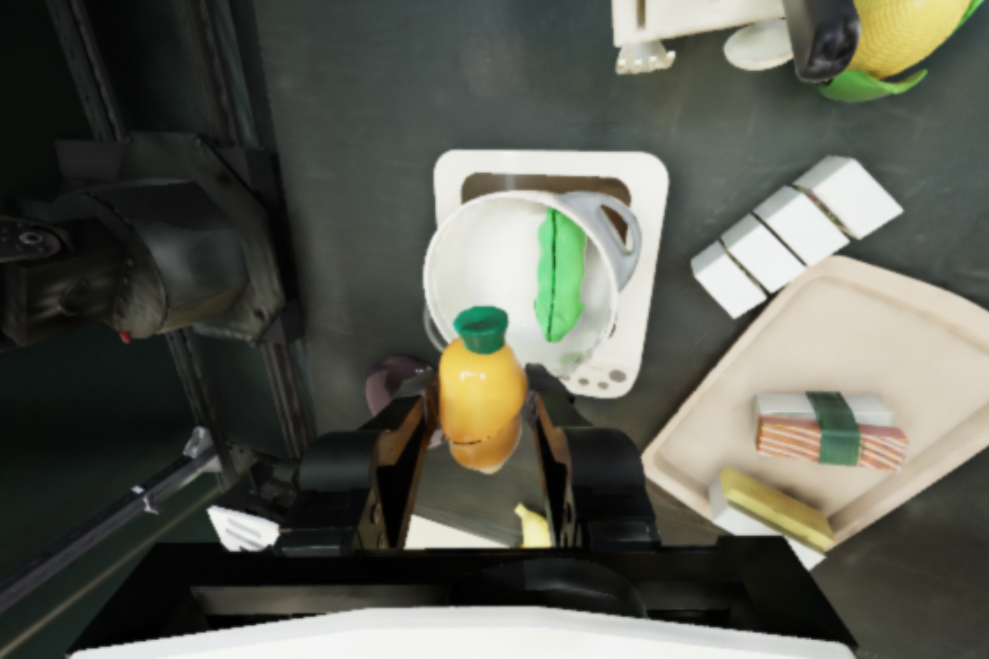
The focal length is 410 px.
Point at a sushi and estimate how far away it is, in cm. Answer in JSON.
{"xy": [787, 436], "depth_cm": 26.4}
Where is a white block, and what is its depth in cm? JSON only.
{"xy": [711, 263], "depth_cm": 24.1}
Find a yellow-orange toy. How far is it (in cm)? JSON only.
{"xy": [482, 374], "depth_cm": 14.9}
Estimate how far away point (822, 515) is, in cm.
30.3
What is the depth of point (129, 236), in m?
0.30
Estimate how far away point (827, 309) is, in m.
0.26
